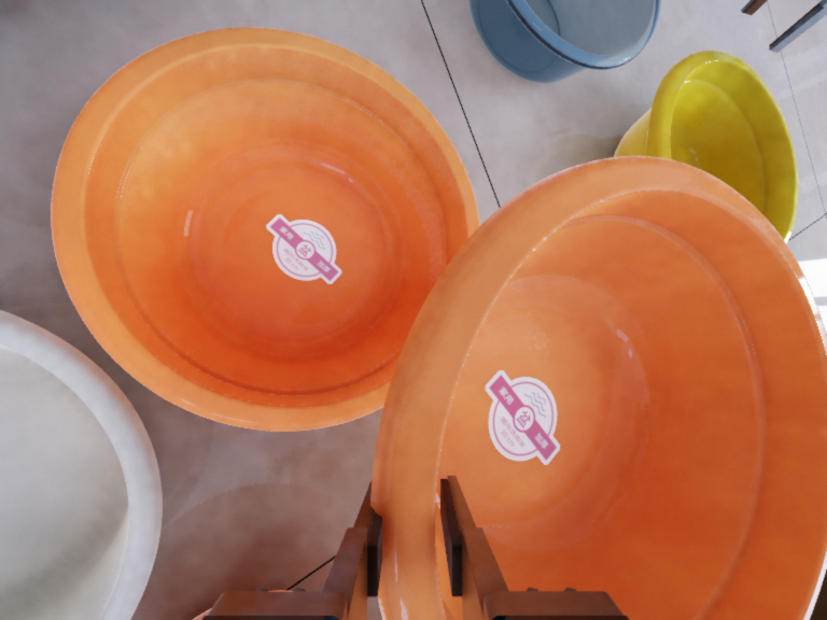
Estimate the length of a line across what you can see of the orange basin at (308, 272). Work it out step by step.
Physical size ≈ 28.5 cm
Opposite edges: (159, 395), (343, 47)
Apparent size = sqrt((343 - 159)^2 + (395 - 47)^2) = 394 px
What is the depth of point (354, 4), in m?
0.410
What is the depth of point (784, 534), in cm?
22.3
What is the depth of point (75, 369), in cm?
21.8
